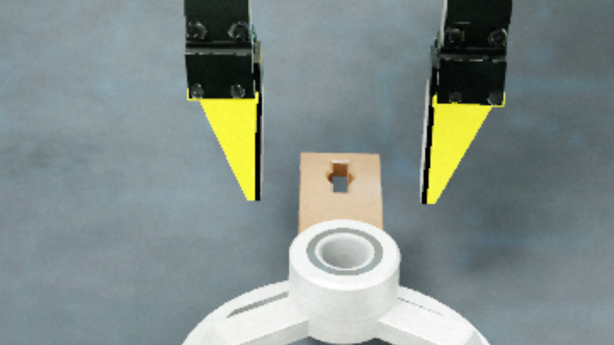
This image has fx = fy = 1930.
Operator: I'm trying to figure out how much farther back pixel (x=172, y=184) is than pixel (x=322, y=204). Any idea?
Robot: Approximately 3.4 in.
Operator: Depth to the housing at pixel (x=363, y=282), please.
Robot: 20.1 in from the camera.
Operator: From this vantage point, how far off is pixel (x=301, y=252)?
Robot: I'd say 20.5 in.
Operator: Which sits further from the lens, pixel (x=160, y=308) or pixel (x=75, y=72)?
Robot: That would be pixel (x=75, y=72).
